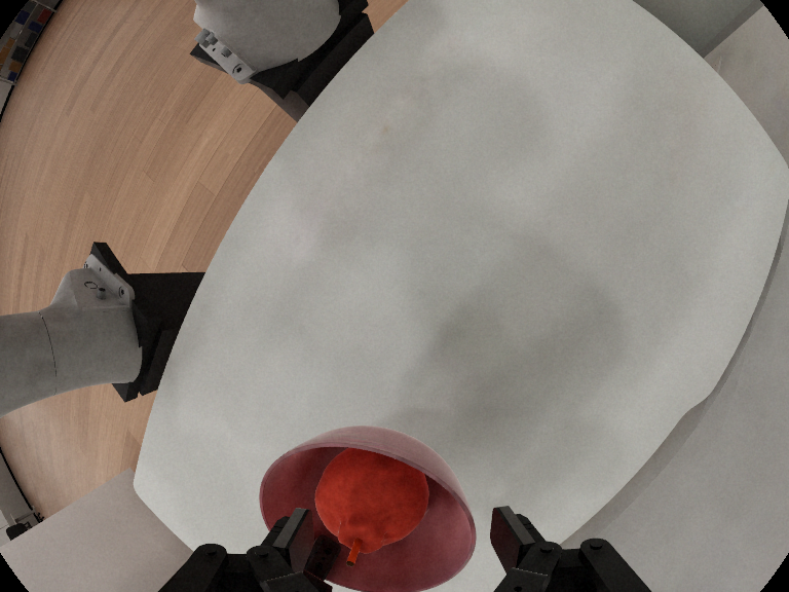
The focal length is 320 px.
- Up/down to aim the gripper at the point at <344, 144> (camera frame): up
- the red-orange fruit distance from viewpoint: 180 mm
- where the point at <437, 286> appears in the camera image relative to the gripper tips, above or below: above
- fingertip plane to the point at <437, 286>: 157 mm
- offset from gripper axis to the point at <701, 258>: right: 348 mm, then up: 169 mm
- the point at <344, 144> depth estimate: 311 mm
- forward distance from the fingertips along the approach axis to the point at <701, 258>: 99 mm
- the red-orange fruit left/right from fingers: left: 23 mm
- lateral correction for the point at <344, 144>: left: 56 mm
